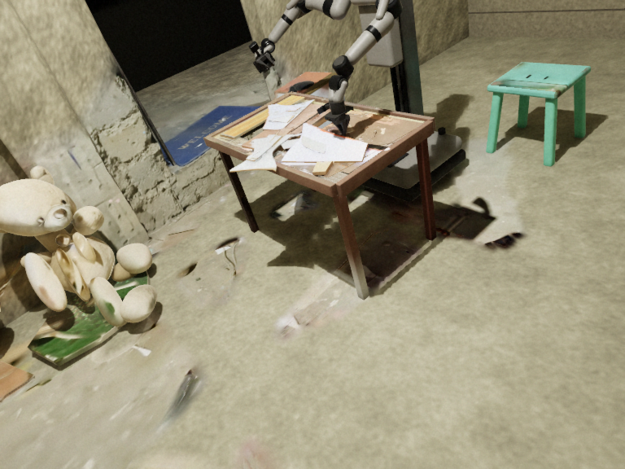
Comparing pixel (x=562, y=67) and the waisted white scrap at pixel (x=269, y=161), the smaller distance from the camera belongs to the waisted white scrap at pixel (x=269, y=161).
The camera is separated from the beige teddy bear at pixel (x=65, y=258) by 204 centimeters.
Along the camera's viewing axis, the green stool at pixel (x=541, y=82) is 214 centimeters out.
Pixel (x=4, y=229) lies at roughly 193 centimeters from the camera.
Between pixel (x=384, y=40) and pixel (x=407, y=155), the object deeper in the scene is pixel (x=407, y=155).
